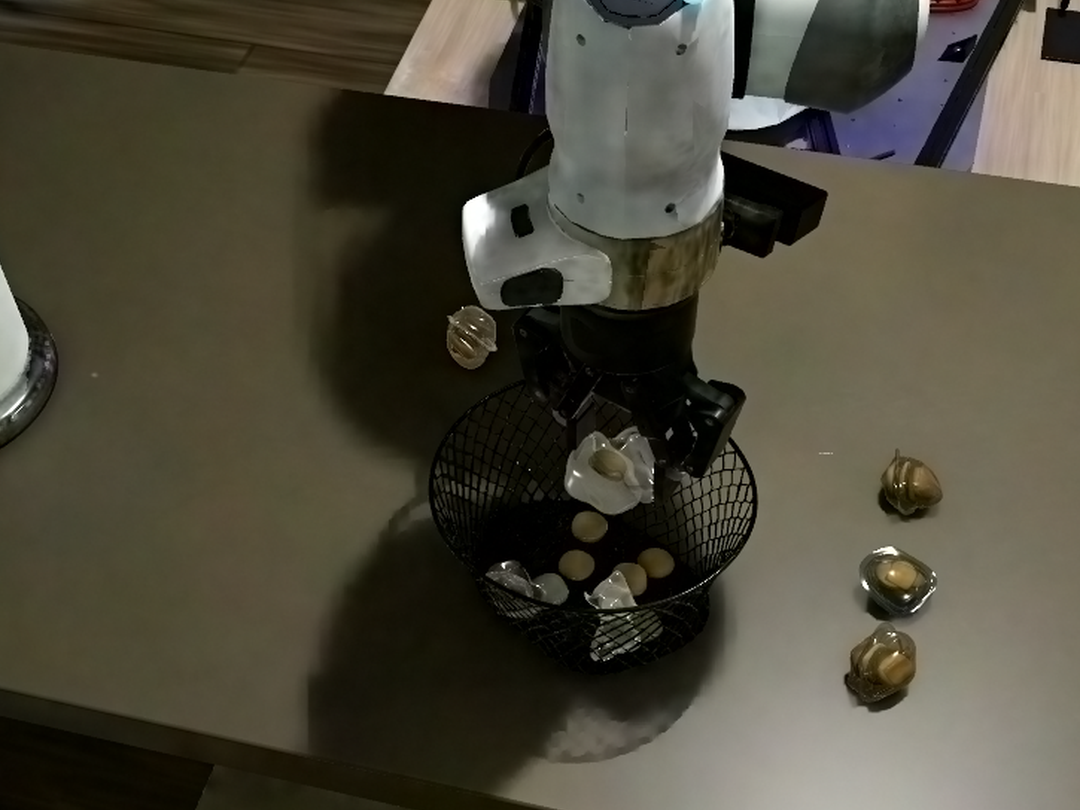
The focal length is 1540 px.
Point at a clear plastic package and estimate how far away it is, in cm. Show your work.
Position in the image: (870, 660)
Opposite edges: (852, 688), (912, 639)
Apparent span = √((912 − 852)² + (688 − 639)²) = 77 px
Actual span ≈ 4.8 cm
Depth = focal length × actual span ÷ apparent span = 1540 × 4.8 ÷ 77 = 96.0 cm
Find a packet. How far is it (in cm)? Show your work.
Position in the image: (916, 581)
Opposite edges: (871, 553), (923, 605)
Apparent span = √((923 − 871)² + (605 − 553)²) = 74 px
Actual span ≈ 4.6 cm
Depth = focal length × actual span ÷ apparent span = 1540 × 4.6 ÷ 74 = 95.7 cm
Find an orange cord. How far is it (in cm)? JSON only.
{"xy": [961, 5], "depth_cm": 156.2}
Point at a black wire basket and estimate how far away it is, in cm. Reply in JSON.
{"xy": [577, 660], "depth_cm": 97.8}
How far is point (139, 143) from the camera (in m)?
1.322
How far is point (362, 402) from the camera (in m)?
1.126
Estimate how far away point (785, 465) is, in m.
1.073
